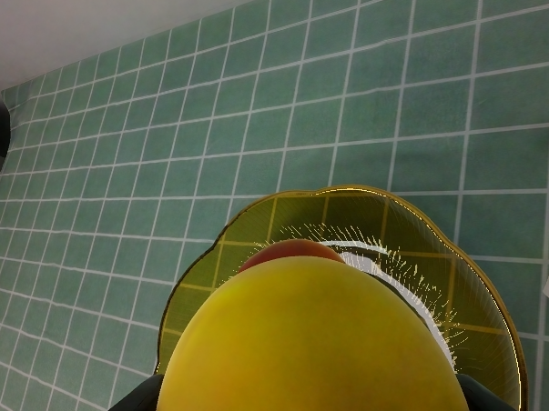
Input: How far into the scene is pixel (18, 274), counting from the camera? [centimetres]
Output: About 58.9 cm
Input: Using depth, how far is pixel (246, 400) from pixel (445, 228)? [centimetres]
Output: About 23.5 cm
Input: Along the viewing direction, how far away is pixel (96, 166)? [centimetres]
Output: About 55.2 cm
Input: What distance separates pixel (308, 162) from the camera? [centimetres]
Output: About 36.3 cm
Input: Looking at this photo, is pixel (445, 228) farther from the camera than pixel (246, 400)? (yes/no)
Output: Yes
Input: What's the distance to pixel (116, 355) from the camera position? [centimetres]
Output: About 43.3 cm
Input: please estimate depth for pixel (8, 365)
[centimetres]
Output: About 53.9 cm
